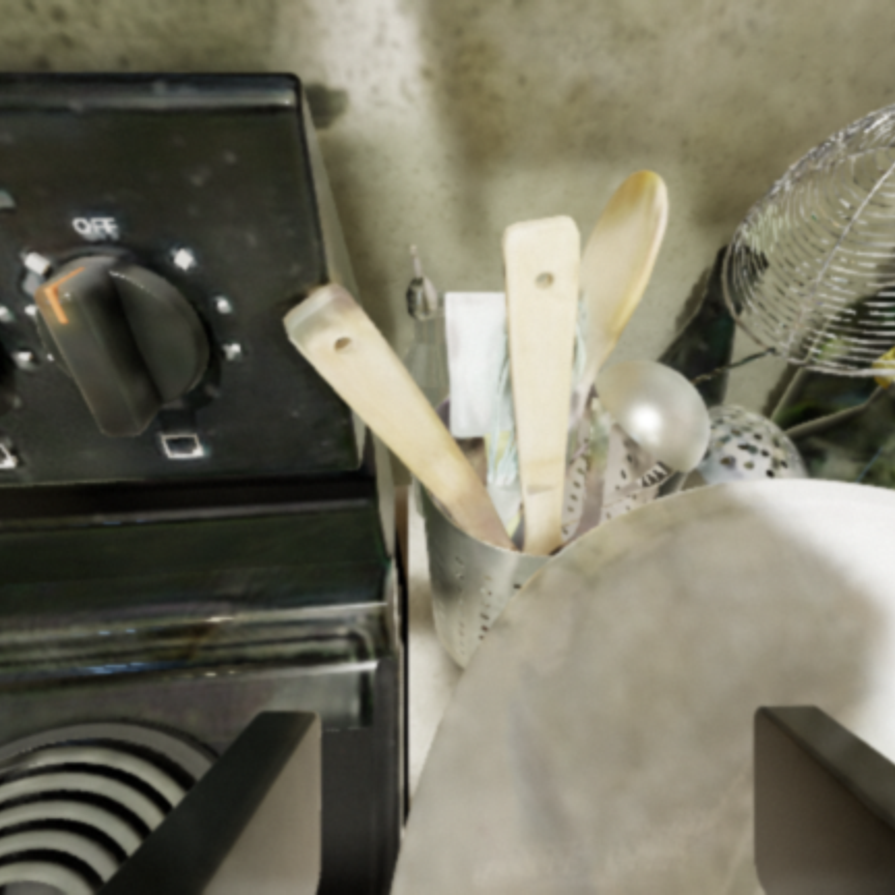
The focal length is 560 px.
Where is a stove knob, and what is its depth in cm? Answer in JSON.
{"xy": [131, 332], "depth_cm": 18.2}
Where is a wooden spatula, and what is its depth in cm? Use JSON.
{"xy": [527, 299], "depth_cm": 20.3}
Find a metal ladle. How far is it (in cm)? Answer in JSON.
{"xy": [639, 411], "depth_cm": 21.7}
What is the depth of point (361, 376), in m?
0.20
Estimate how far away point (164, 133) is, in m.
0.17
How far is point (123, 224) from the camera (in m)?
0.18
